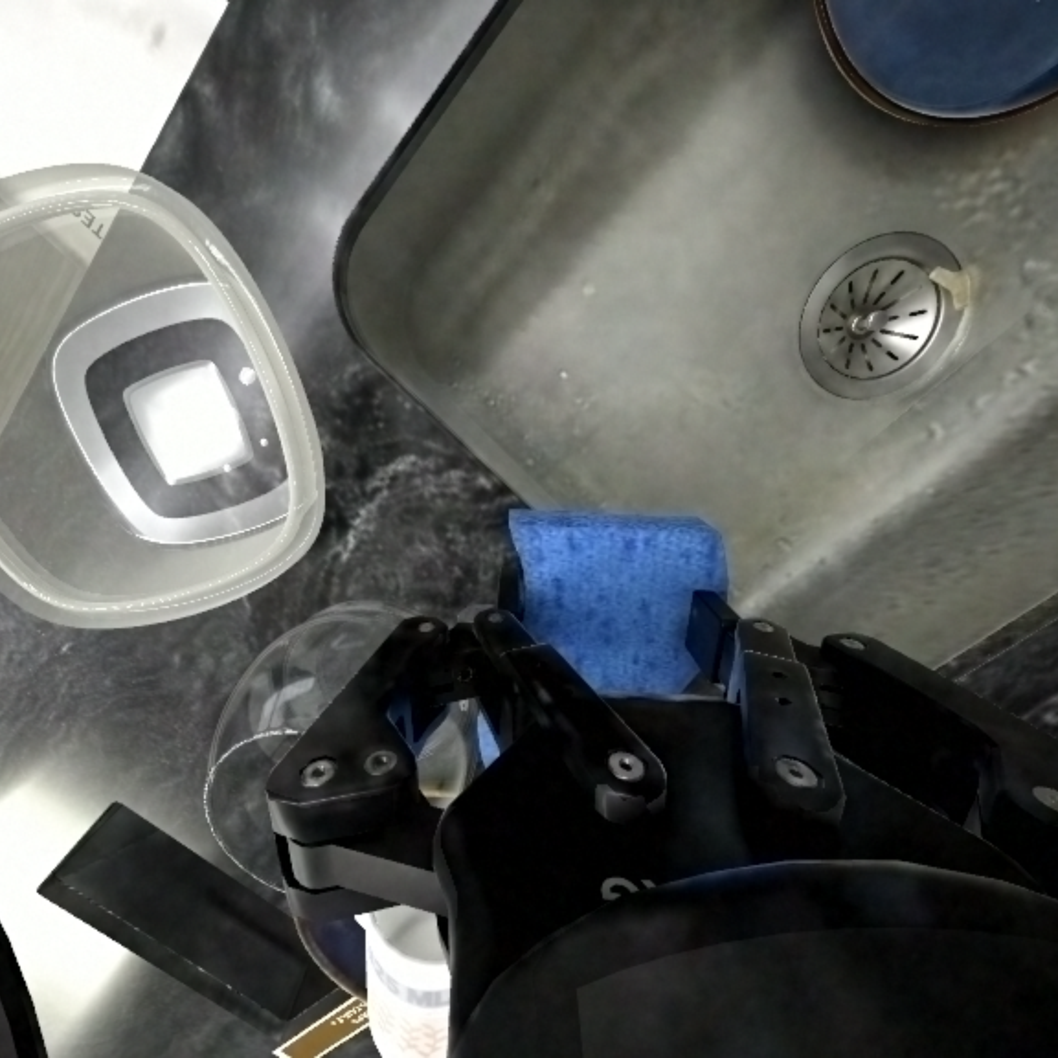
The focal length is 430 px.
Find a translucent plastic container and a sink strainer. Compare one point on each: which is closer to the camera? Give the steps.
Translucent plastic container: at (17, 353), depth ≈ 21.1 cm
Sink strainer: at (873, 318), depth ≈ 32.4 cm
Depths: 21.1 < 32.4
Closer: translucent plastic container
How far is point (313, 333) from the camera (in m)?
0.21
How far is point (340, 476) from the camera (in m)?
0.23
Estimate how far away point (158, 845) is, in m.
0.42
